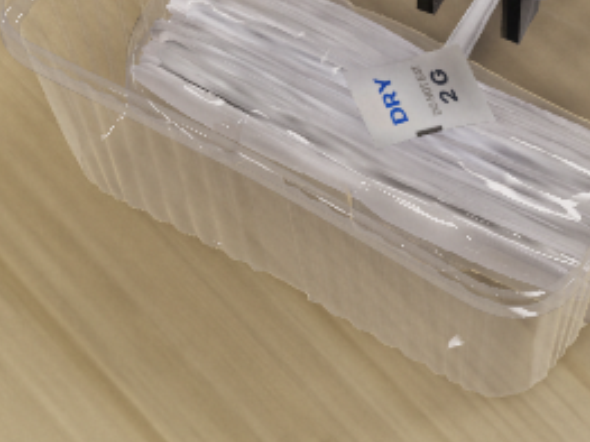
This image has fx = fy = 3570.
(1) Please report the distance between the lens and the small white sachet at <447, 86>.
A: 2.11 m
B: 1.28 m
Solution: B
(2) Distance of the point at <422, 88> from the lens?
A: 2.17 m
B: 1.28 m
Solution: B
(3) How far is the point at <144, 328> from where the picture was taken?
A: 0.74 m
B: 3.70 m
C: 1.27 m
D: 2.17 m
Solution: C
